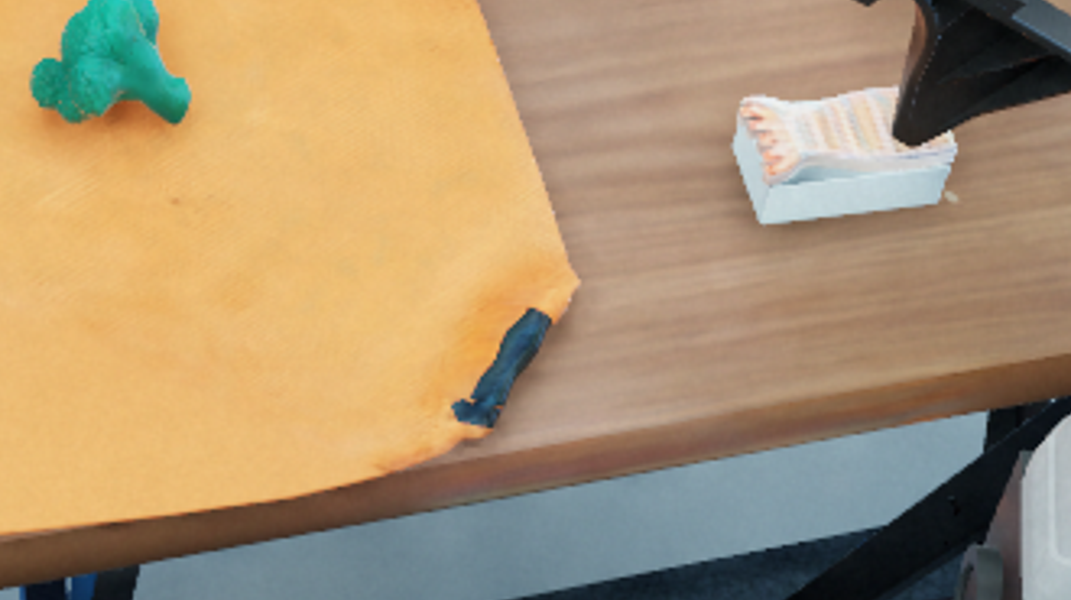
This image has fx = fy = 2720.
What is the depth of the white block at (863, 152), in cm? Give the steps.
Actual span ~ 7.4 cm
Edge pixels: (740, 162), (953, 145)
Apparent span = sqrt((953 - 740)**2 + (162 - 145)**2) = 214 px
Distance = focal length * actual span / apparent span = 2720 * 7.4 / 214 = 94.1 cm
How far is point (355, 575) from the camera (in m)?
1.610
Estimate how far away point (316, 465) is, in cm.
86.8
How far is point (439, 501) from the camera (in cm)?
87.8
